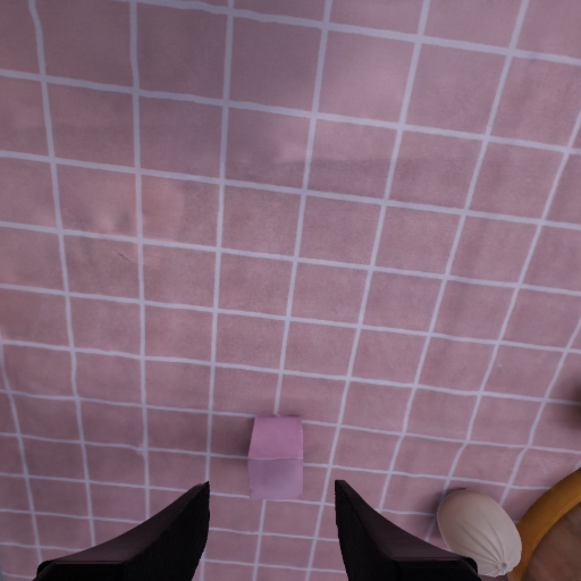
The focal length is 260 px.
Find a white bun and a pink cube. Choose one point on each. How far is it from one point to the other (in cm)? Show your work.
White bun: pixel (474, 514), depth ≈ 18.2 cm
Pink cube: pixel (275, 462), depth ≈ 15.3 cm
Offset across the image ≈ 15.2 cm
Depth offset = 18.2 − 15.3 = 2.9 cm
Total distance = √(offset across the image² + depth offset²) = √(15.2² + 2.9²) = 15.5 cm
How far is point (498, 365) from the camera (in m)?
0.176
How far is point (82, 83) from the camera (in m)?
0.134
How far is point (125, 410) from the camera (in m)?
0.185
